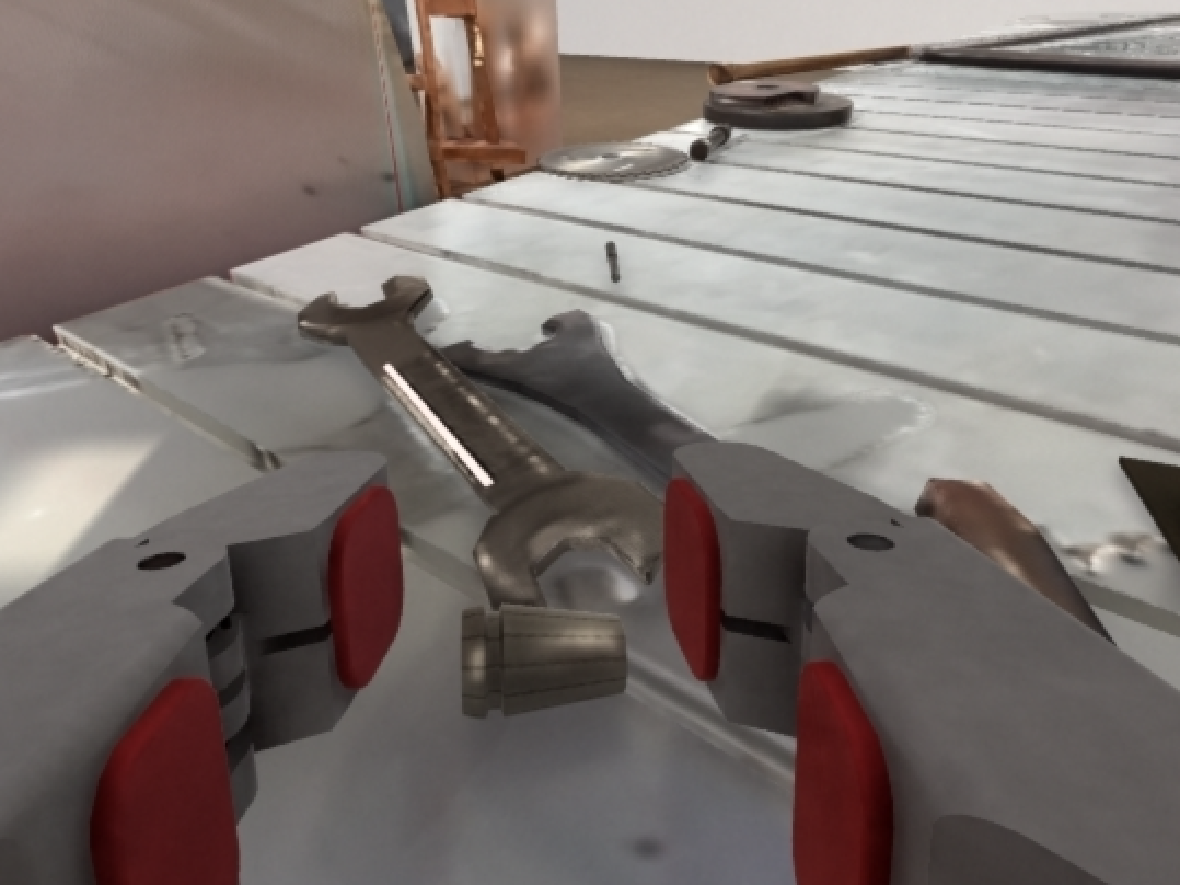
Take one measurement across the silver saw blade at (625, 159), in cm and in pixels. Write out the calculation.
True size ≈ 11.6 cm
Endpoints: (536, 159), (686, 159)
Apparent size = 686 - 536 = 150 px
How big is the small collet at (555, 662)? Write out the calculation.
True size ≈ 3.4 cm
Endpoints: (462, 662), (628, 662)
Apparent size = 628 - 462 = 166 px
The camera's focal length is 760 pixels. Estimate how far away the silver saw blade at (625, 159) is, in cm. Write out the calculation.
Distance = focal length × true size / apparent size = 760 × 11.6 / 150 = 58.8 cm
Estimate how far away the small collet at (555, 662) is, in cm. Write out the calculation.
Distance = focal length × true size / apparent size = 760 × 3.4 / 166 = 15.6 cm
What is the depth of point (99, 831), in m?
0.065
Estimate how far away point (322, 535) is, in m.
0.118
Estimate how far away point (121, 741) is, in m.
0.069
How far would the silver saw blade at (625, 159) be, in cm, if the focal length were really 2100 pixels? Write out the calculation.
Distance = focal length × true size / apparent size = 2100 × 11.6 / 150 = 162.4 cm
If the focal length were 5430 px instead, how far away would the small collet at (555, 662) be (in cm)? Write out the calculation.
Distance = focal length × true size / apparent size = 5430 × 3.4 / 166 = 111.2 cm
